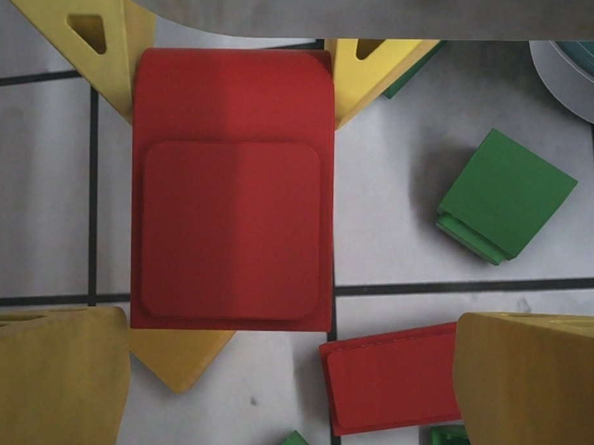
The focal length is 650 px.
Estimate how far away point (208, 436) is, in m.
0.254
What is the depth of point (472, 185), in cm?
22.0
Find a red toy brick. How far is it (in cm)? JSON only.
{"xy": [214, 152], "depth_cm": 9.7}
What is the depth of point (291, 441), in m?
0.231
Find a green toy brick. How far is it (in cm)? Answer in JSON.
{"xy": [490, 200], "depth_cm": 21.9}
